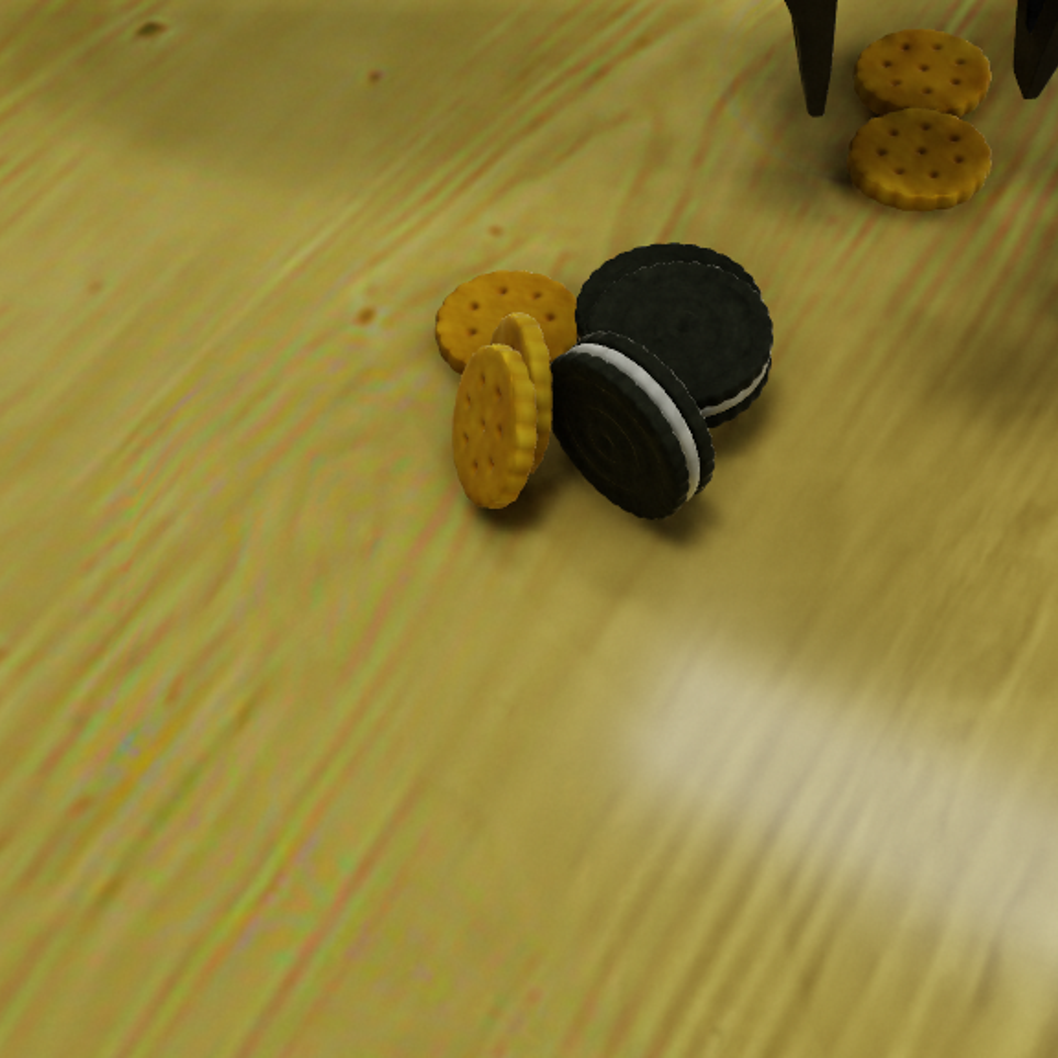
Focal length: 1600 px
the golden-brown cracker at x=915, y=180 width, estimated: 1.3 in
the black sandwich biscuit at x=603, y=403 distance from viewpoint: 12.6 in
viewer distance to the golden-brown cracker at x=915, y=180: 15.3 in
